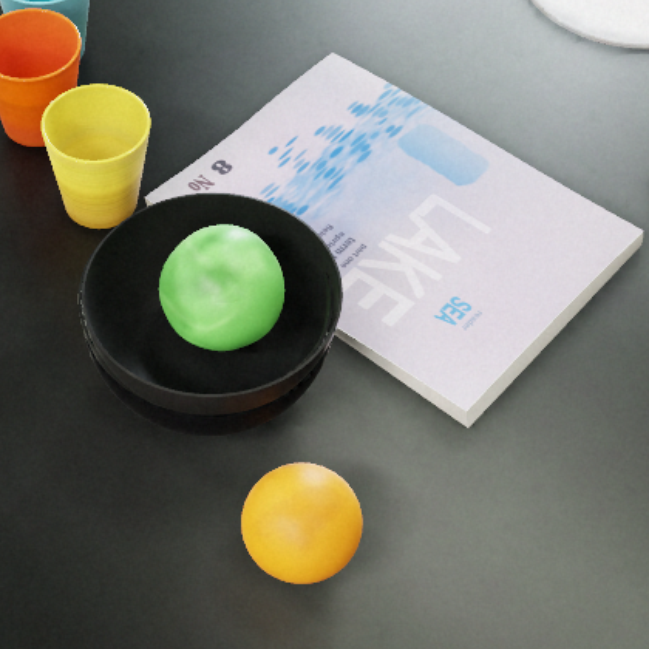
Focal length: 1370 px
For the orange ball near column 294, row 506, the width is 72 mm.
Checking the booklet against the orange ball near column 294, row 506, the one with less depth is the orange ball.
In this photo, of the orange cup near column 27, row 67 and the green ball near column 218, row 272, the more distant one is the orange cup.
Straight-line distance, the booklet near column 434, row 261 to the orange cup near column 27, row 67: 353 mm.
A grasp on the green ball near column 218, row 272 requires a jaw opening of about 80 mm.
